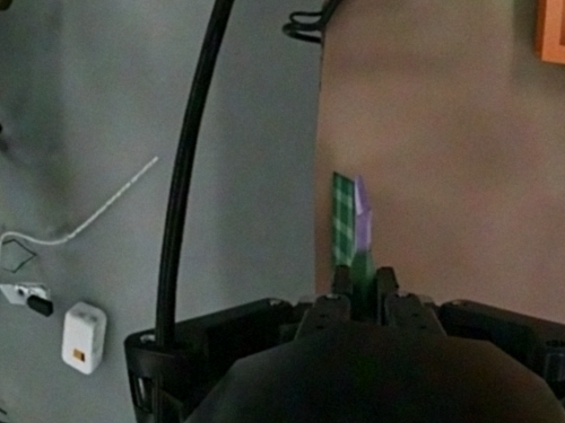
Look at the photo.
<question>The point at [116, 209] nearer to the lens than the point at [483, 113]?
A. Yes B. No</question>
<answer>B</answer>
<question>What distance separates the white case at [85, 323] from the camera?
A. 1.0 m B. 1.5 m</question>
<answer>B</answer>
<question>Which is the more faraway one, the point at [264, 352] or the point at [559, 176]?
A. the point at [264, 352] B. the point at [559, 176]</question>
<answer>B</answer>
